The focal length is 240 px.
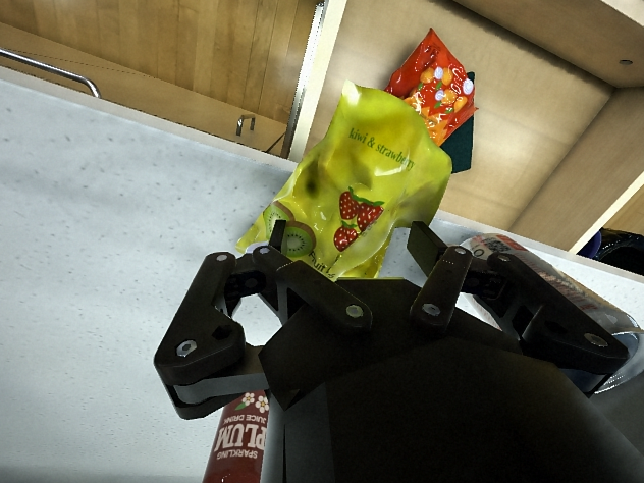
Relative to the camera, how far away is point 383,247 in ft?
0.656

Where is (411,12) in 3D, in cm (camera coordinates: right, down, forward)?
(9.2, -23.6, 24.9)

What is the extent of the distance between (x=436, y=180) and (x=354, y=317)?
10.7 cm

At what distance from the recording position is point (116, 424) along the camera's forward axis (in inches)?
12.55

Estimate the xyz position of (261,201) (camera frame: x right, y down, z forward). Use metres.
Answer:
(-0.046, -0.030, 0.181)

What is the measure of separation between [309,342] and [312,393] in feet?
0.093

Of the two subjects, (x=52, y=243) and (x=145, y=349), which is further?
(x=145, y=349)

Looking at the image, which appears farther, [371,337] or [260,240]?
[260,240]

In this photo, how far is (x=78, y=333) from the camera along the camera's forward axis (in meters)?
0.237

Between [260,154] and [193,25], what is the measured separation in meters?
0.931

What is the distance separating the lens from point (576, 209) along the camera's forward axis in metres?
0.300

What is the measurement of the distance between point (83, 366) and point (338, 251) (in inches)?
12.59

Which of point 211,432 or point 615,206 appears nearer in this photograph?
point 615,206

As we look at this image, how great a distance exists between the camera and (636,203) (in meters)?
1.164

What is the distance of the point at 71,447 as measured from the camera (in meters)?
0.343

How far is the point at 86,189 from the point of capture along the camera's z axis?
170mm

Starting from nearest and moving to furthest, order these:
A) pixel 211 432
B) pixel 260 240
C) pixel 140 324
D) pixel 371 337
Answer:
pixel 371 337 < pixel 260 240 < pixel 140 324 < pixel 211 432

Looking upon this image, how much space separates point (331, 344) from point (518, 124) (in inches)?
15.09

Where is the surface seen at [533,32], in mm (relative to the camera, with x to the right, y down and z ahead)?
(217, -215, 249)

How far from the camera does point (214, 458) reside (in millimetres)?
202

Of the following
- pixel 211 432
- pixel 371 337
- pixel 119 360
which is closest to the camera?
pixel 371 337

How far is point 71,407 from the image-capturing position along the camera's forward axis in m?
0.295

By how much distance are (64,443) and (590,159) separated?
0.794 meters
